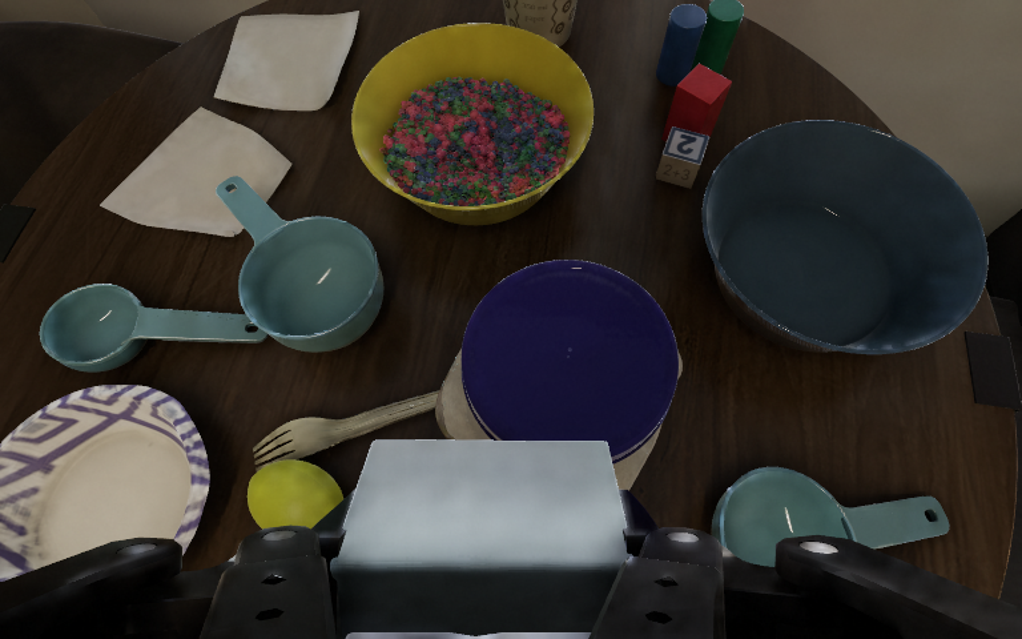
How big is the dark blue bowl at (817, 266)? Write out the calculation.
Real span ≈ 16.0 cm
Edge pixels: (845, 121), (845, 351)
Apparent span = 351 − 121 = 230 px
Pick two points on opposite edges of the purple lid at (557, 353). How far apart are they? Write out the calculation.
Real span ≈ 9.1 cm
Edge pixels: (464, 335), (677, 378)
Apparent span = √((677 − 464)² + (378 − 335)²) = 217 px
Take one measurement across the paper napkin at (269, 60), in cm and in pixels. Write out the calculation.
Real span ≈ 11.3 cm
Edge pixels: (226, 60), (344, 60)
Apparent span = 344 − 226 = 118 px
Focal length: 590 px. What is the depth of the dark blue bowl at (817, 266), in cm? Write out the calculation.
Distance = focal length × real span ÷ apparent span = 590 × 16.0 ÷ 230 = 41.0 cm
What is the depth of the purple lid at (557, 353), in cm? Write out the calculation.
Distance = focal length × real span ÷ apparent span = 590 × 9.1 ÷ 217 = 24.7 cm
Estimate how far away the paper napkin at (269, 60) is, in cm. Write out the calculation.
Distance = focal length × real span ÷ apparent span = 590 × 11.3 ÷ 118 = 56.5 cm
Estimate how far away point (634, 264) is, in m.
0.44
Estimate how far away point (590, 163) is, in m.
0.48
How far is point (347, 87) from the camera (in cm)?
52.6
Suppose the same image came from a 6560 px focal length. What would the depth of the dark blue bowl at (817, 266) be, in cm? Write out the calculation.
Distance = focal length × real span ÷ apparent span = 6560 × 16.0 ÷ 230 = 456.3 cm
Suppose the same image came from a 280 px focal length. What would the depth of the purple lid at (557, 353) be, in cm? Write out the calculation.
Distance = focal length × real span ÷ apparent span = 280 × 9.1 ÷ 217 = 11.7 cm
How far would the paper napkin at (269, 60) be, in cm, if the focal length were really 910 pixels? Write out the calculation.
Distance = focal length × real span ÷ apparent span = 910 × 11.3 ÷ 118 = 87.1 cm
